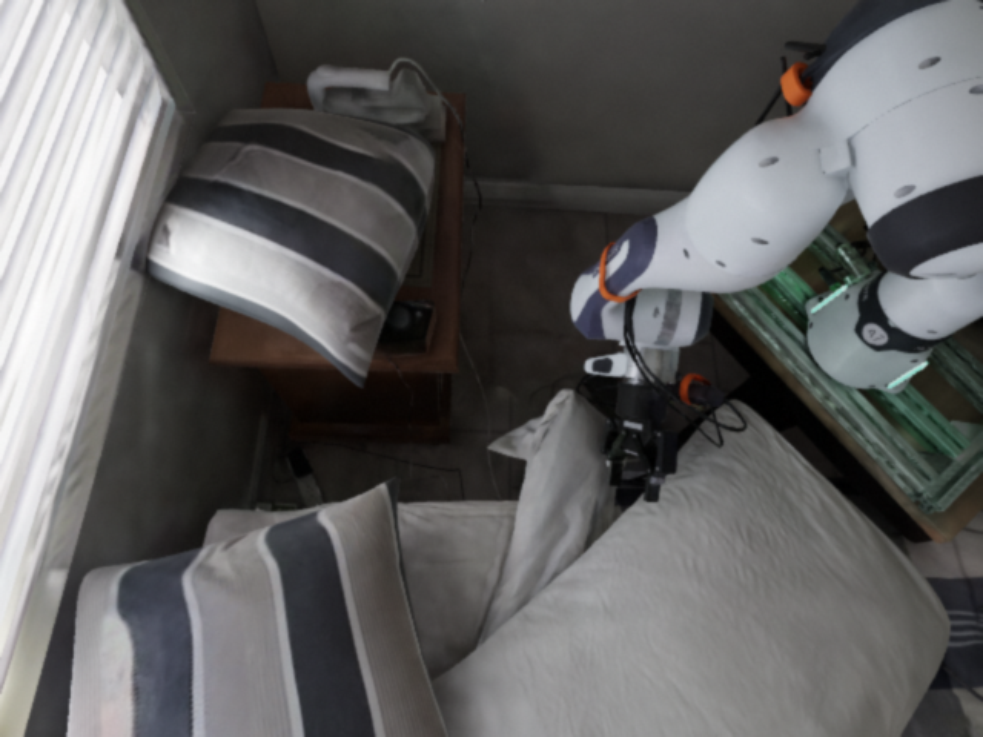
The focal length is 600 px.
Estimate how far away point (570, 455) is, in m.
0.938
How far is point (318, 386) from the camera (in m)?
1.252
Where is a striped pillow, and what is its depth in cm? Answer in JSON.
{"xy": [335, 269], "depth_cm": 87.7}
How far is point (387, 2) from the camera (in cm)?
132.3
